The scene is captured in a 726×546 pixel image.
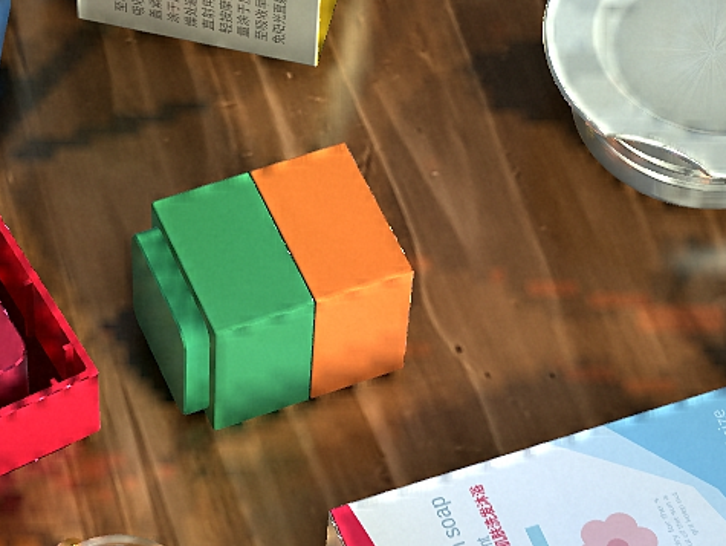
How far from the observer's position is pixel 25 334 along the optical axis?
0.578m

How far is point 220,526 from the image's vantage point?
563 mm

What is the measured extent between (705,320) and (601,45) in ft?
0.189

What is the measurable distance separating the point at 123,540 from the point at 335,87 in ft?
0.406

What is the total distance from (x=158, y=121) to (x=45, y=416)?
0.277 ft

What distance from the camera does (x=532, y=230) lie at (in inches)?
23.81

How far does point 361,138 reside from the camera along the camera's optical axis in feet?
2.020

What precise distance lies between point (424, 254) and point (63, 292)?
6.9 centimetres

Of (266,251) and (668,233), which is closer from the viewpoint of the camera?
(266,251)

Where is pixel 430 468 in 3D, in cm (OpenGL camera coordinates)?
(1.2, -3.6, -57.2)

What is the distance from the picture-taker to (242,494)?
0.567 m

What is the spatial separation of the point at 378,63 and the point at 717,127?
2.85 inches

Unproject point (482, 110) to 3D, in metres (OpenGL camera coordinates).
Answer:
(0.024, 0.032, -0.621)

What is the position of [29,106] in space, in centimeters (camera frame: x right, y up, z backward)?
(-6.6, 3.3, -61.7)

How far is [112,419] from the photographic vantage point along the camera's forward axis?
0.575m

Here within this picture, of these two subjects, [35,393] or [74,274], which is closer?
[35,393]

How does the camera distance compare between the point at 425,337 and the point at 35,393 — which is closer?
the point at 35,393

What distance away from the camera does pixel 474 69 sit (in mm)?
627

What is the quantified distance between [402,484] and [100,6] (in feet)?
0.403

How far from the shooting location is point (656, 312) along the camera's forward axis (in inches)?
23.41

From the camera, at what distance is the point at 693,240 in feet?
1.985
